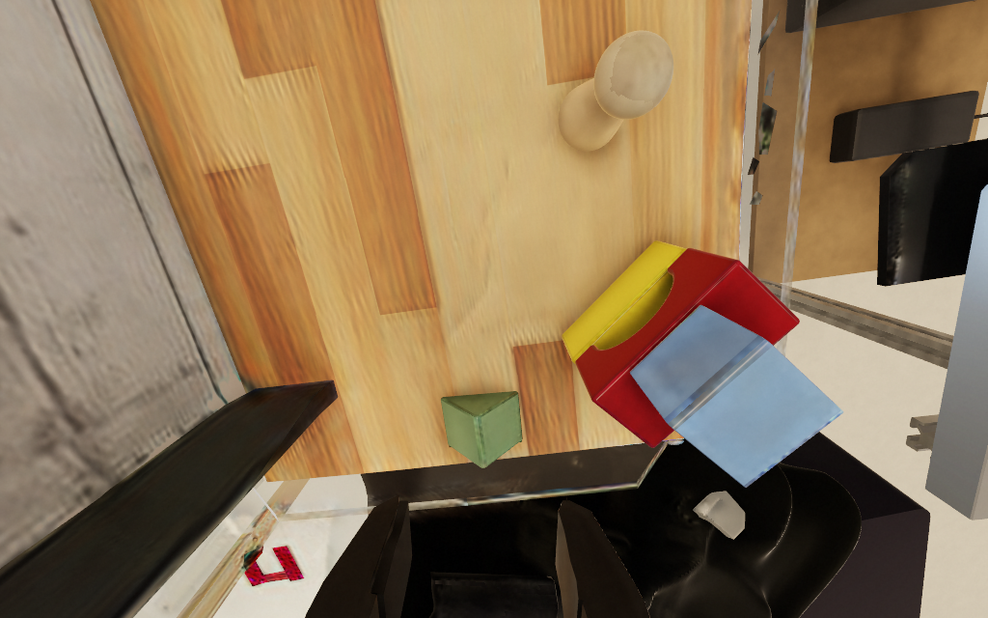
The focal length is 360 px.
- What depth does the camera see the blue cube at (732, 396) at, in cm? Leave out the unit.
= 8.3
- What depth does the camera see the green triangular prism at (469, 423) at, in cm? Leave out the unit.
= 17.0
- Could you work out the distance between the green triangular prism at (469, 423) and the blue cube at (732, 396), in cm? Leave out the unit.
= 11.5
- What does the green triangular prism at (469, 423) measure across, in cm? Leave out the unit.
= 3.9
